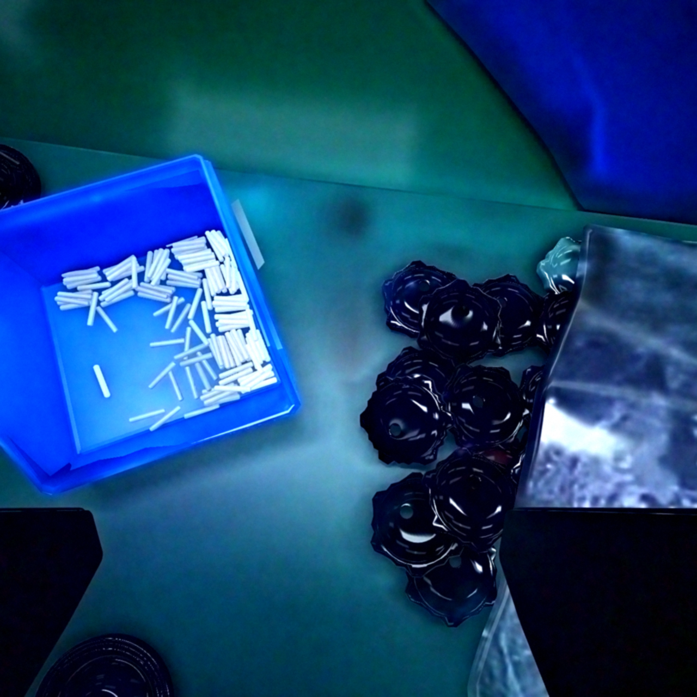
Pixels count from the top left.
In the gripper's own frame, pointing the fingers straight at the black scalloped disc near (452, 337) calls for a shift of 6.3 cm to the right and 4.1 cm down.
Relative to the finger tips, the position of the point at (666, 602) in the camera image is lower.
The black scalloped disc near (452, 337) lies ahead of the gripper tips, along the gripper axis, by 17.8 cm.
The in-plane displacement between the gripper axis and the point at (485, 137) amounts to 10.5 cm to the right and 4.7 cm up.
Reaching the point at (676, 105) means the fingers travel 22.9 cm to the right, 6.7 cm up and 31.7 cm forward.
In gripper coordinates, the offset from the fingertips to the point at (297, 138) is 2.6 cm to the left, 4.7 cm up and 31.9 cm forward.
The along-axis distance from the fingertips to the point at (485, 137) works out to 32.2 cm.
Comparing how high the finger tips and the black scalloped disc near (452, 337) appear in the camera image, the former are lower.
